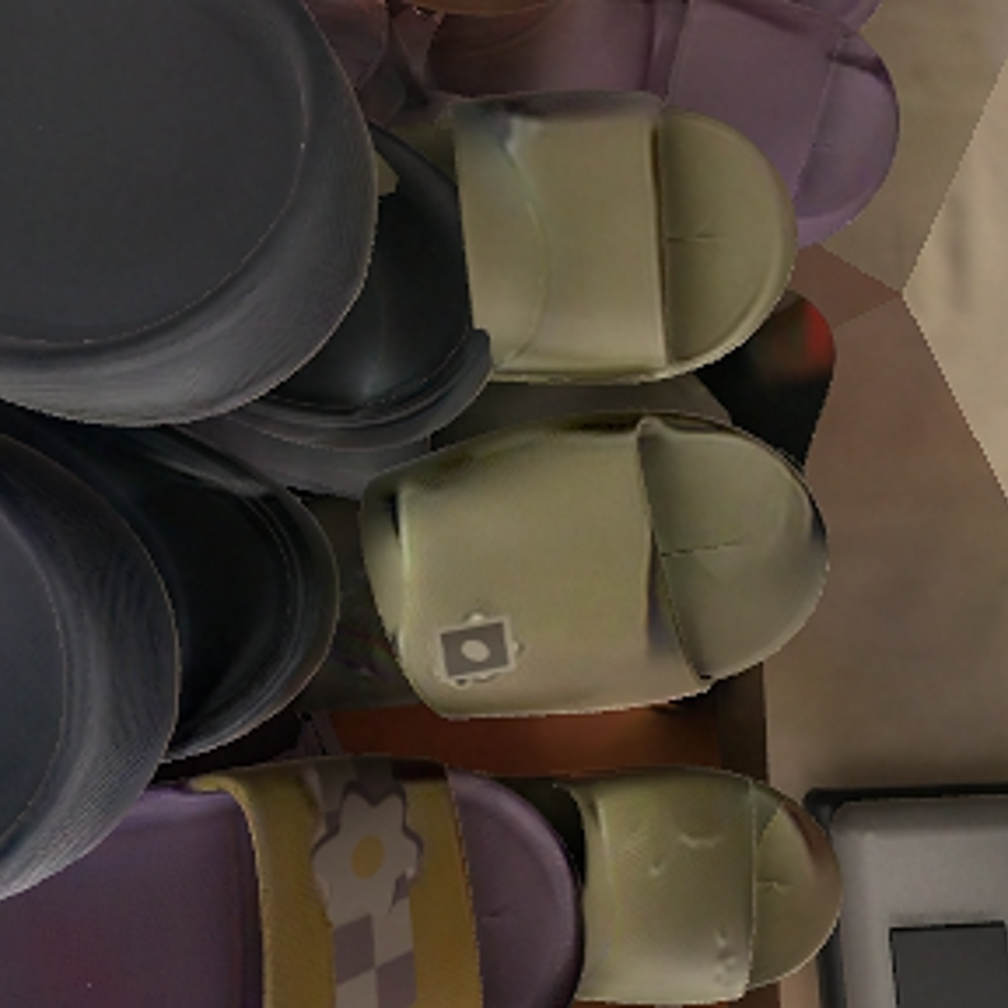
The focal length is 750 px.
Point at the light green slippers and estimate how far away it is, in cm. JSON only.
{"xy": [425, 558], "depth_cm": 21.8}
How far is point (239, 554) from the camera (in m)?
0.194
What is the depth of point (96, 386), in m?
0.112
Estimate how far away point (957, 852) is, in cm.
93.9
